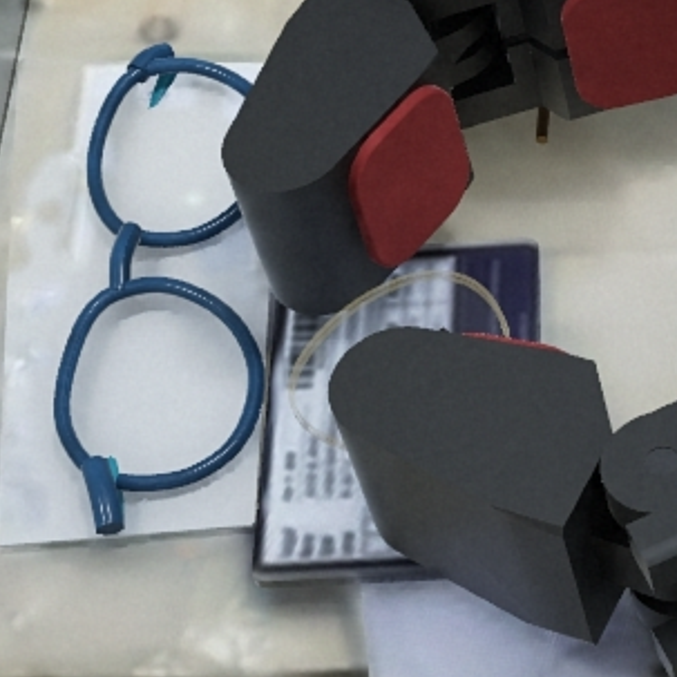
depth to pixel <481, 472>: 46.3 cm
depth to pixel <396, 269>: 56.2 cm
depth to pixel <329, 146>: 51.9 cm
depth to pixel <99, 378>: 55.5 cm
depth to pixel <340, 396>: 48.0 cm
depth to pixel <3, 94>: 61.2 cm
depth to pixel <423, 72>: 52.5 cm
